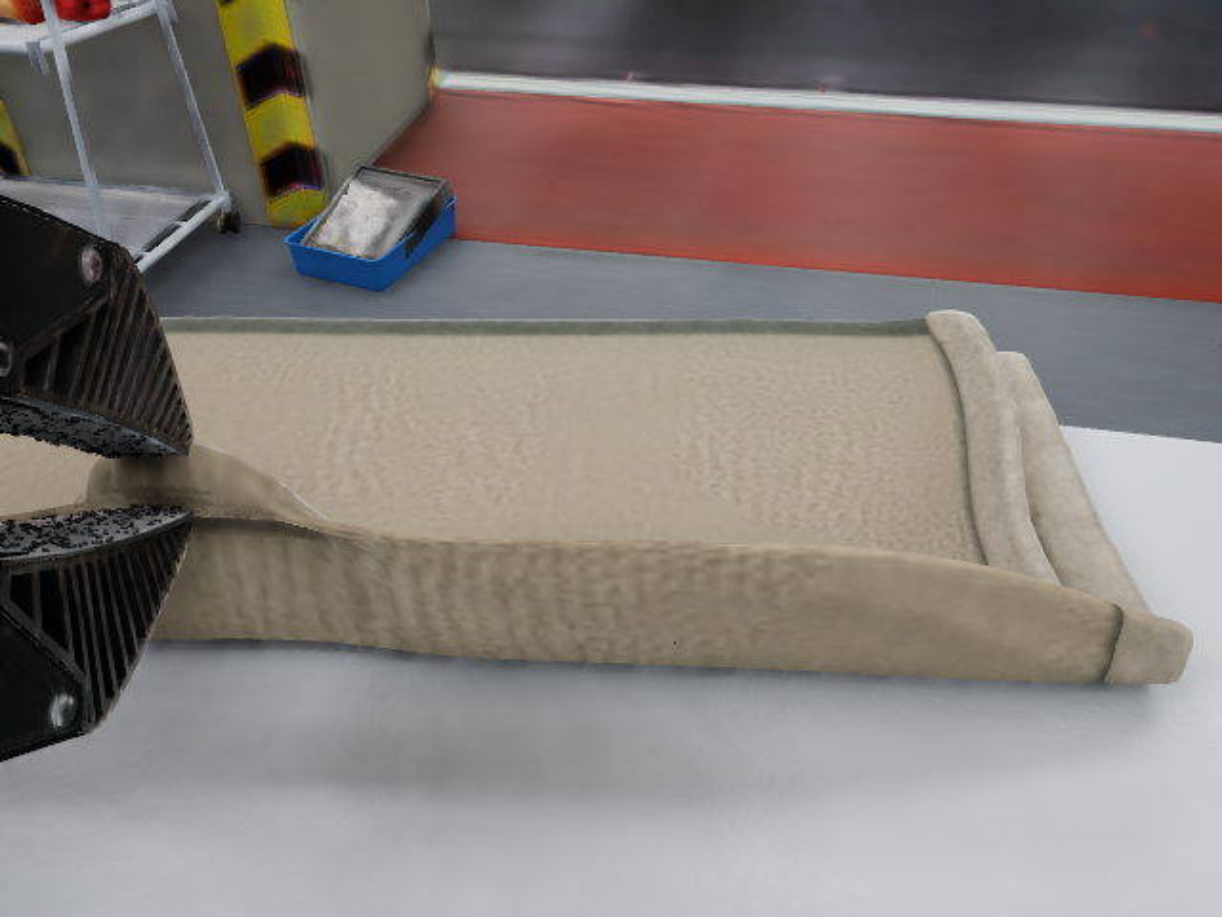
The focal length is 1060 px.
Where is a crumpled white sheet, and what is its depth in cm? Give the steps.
Pixel: (363, 205)
Edges: (340, 201), (385, 233)
Span in pixels = sqrt((385 - 340)^2 + (233 - 201)^2) = 55 px
Physical span: about 10.5 cm
Depth = focal length * physical span / span in pixels = 1060 * 10.5 / 55 = 202.4 cm
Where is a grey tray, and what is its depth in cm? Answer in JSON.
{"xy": [415, 218], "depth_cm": 198.0}
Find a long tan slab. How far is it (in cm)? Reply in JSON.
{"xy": [737, 444], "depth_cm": 28.1}
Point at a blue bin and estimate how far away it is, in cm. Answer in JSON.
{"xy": [440, 232], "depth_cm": 207.4}
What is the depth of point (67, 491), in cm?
27.2
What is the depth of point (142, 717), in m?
0.221
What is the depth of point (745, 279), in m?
1.961
